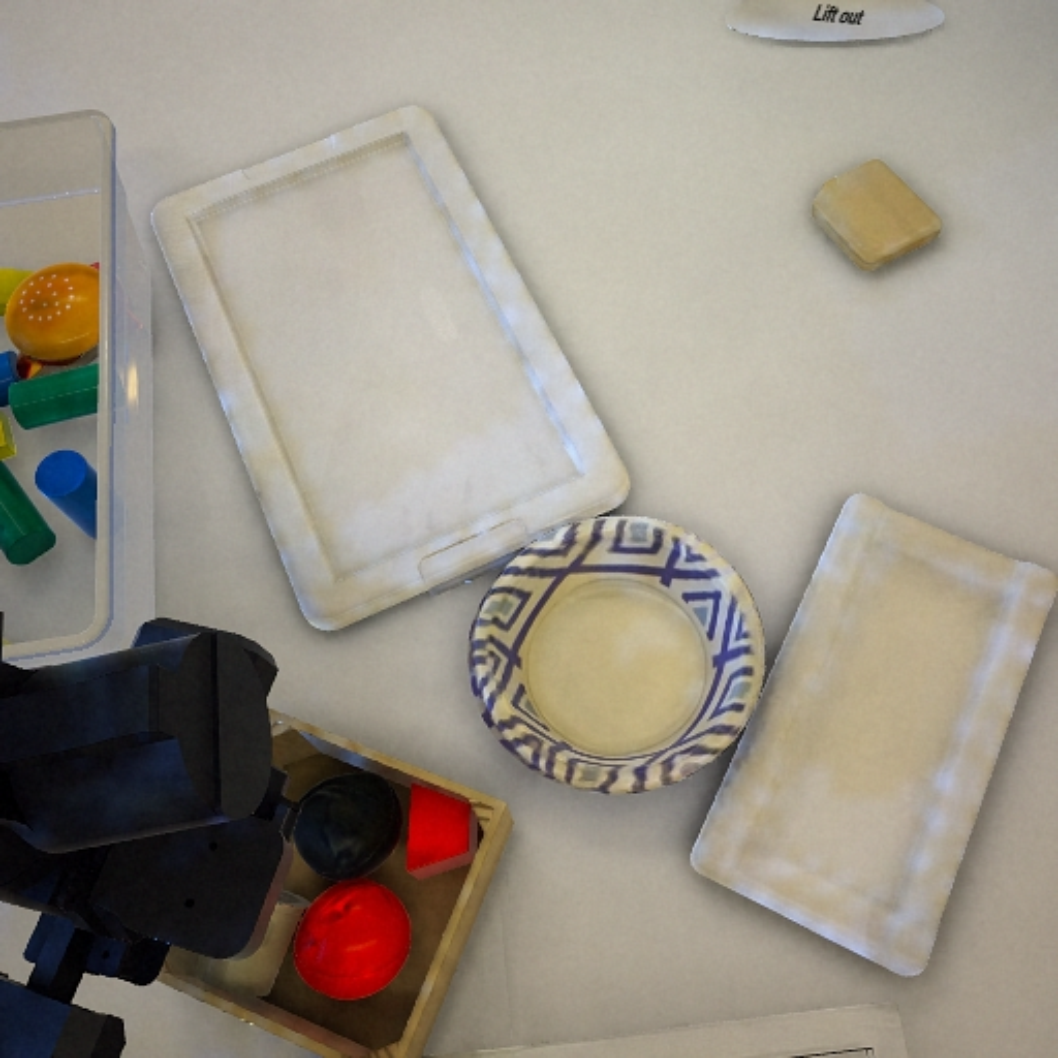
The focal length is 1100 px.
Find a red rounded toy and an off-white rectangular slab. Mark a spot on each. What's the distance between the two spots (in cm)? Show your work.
Red rounded toy: at (354, 939), depth: about 51.4 cm
Off-white rectangular slab: at (414, 375), depth: about 68.1 cm
Gap across the image: about 28.8 cm
Depth gap = 68.1 - 51.4 = 16.7 cm
Distance = sqrt(gap across the image^2 + depth gap^2) = sqrt(28.8^2 + 16.7^2) = 33.3 cm
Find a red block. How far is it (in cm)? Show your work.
Location: (447, 837)
Edge pixels: (409, 831), (477, 835)
Apparent size = sqrt((477 - 409)^2 + (835 - 831)^2) = 68 px
Actual size: about 3.5 cm
Depth = focal length * actual size / apparent size = 1100 * 3.5 / 68 = 56.6 cm
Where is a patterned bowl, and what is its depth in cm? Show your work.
Location: (645, 606)
Edge pixels: (515, 758), (719, 554)
Apparent size = sqrt((719 - 515)^2 + (758 - 554)^2) = 288 px
Actual size: about 15.2 cm
Depth = focal length * actual size / apparent size = 1100 * 15.2 / 288 = 58.1 cm
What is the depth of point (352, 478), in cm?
65.5
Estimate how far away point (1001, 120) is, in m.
0.743
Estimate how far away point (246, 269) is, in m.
0.719
